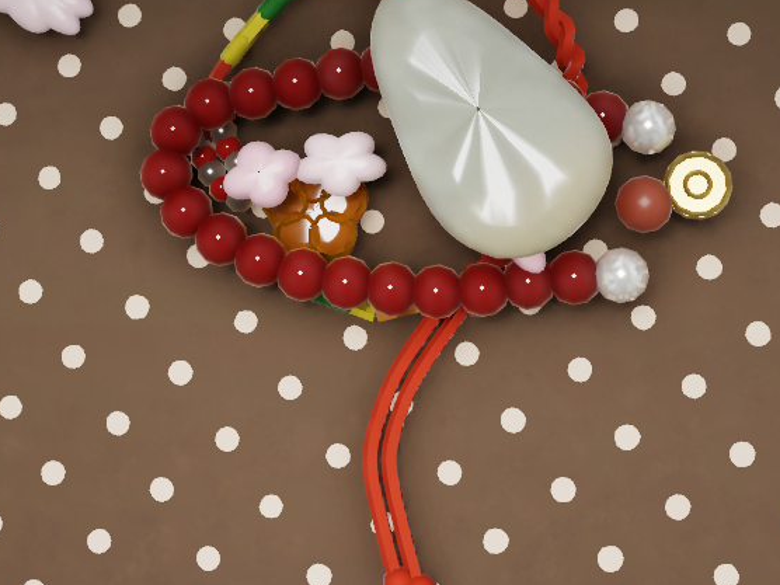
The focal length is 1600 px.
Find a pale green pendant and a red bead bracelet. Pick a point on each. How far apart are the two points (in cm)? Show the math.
Pale green pendant: pixel (483, 107), depth ≈ 22.2 cm
Red bead bracelet: pixel (201, 100), depth ≈ 23.4 cm
Gap across the image ≈ 4.1 cm
Depth gap = 23.4 - 22.2 = 1.2 cm
Distance = √(gap across the image² + depth gap²) = √(4.1² + 1.2²) = 4.3 cm
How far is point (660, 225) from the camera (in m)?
0.229
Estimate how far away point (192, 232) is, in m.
0.234
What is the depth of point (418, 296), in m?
0.230
